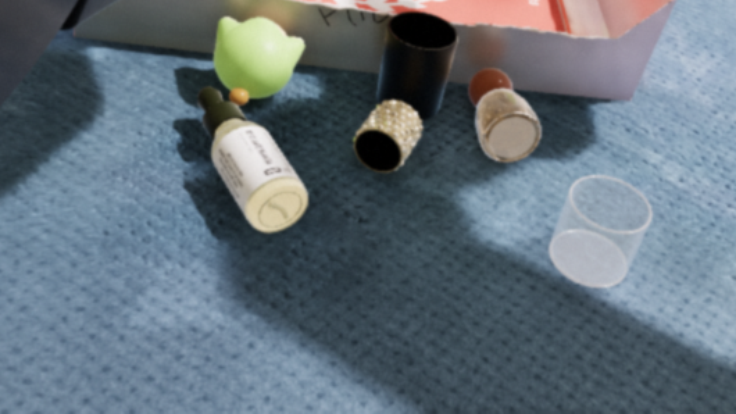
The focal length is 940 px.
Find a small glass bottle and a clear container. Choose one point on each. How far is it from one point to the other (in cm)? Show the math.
Small glass bottle: pixel (249, 166), depth: about 39.4 cm
Clear container: pixel (583, 235), depth: about 40.0 cm
Difference in the image plane: about 14.3 cm
Depth difference = 40.0 - 39.4 = 0.6 cm
Total distance = sqrt(difference in the image plane^2 + depth difference^2) = sqrt(14.3^2 + 0.6^2) = 14.3 cm
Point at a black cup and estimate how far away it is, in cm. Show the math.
Location: (428, 38)
Edge pixels: (382, 55), (449, 72)
Apparent span = sqrt((449 - 382)^2 + (72 - 55)^2) = 69 px
True span: about 3.4 cm
Distance from the camera = focal length * true span / apparent span = 940 * 3.4 / 69 = 46.3 cm
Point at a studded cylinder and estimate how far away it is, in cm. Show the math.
Location: (371, 147)
Edge pixels: (367, 166), (408, 105)
Apparent span = sqrt((408 - 367)^2 + (166 - 105)^2) = 73 px
True span: about 3.5 cm
Distance from the camera = focal length * true span / apparent span = 940 * 3.5 / 73 = 45.1 cm
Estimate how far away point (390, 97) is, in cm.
47.8
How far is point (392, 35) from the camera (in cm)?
46.0
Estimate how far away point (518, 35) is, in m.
0.50
